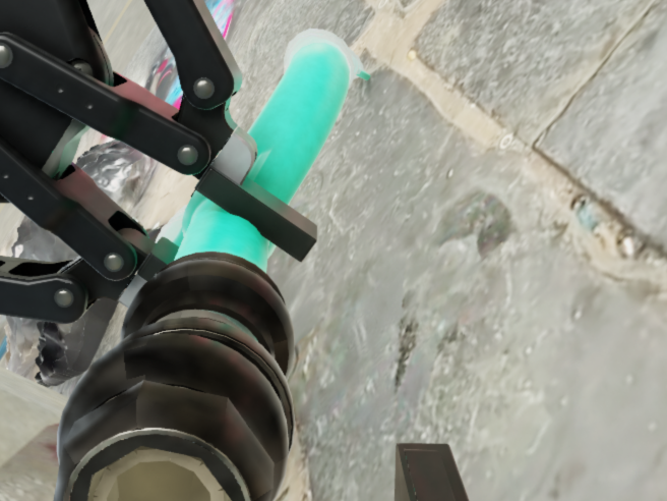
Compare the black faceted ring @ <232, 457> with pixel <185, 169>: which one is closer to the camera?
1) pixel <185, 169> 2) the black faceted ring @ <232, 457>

2

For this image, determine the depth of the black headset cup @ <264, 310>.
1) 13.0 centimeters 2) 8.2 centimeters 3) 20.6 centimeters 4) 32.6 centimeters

3

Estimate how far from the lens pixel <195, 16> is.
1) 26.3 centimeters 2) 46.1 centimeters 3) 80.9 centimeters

1

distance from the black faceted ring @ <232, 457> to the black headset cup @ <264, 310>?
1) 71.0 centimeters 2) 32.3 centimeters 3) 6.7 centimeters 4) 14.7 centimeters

3

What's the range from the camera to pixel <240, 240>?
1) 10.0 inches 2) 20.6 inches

1

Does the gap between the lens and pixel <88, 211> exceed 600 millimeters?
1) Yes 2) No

2

